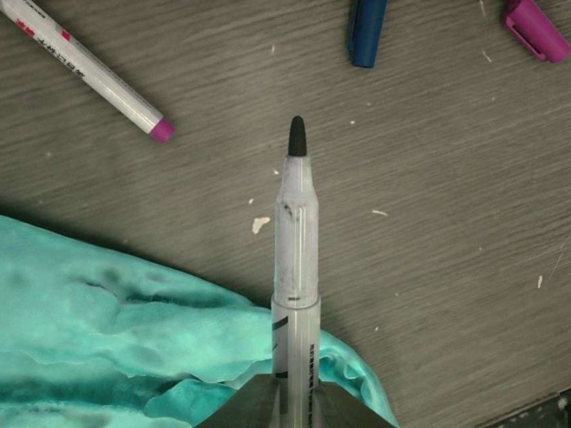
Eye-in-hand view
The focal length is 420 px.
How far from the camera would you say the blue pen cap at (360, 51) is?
19cm.
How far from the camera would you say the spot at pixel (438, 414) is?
28cm.
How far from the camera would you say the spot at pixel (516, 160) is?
24cm.
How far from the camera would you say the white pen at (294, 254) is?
8cm.
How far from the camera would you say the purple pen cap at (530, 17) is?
20cm.
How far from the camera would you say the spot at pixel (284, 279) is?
8cm.
